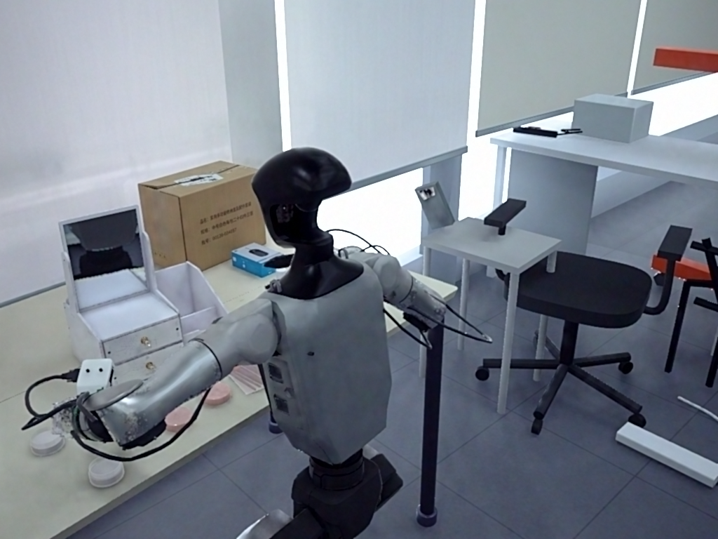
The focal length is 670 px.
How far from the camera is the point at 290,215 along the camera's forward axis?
101.6cm

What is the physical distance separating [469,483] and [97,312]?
1346mm

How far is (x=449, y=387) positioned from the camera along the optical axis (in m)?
2.625

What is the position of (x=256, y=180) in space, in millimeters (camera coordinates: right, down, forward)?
(-145, -126, 944)

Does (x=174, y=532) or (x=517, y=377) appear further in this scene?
(x=517, y=377)

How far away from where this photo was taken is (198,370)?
842 mm

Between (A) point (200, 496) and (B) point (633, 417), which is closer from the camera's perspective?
(A) point (200, 496)

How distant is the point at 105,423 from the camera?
79.7 cm

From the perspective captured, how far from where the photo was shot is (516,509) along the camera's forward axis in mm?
2040

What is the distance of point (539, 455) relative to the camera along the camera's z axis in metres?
2.260

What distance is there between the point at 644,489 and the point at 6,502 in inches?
72.61

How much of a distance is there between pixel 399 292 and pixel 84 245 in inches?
24.05

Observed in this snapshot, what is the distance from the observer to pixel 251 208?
184.5 cm

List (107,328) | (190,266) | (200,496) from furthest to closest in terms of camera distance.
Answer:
(200,496) > (190,266) > (107,328)

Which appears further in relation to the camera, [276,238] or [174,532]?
[174,532]

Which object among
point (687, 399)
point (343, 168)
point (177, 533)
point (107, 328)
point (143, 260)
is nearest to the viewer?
point (343, 168)

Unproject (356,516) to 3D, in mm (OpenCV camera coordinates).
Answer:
(-4, 408, 1098)

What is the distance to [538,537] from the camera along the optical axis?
1.940m

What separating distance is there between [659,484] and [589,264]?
810 millimetres

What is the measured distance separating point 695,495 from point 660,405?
1.563ft

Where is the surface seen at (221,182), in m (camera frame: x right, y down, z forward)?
(-0.359, -0.226, 1.736)

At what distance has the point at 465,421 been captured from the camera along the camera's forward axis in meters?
2.432

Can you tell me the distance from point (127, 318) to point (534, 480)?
1.456 metres
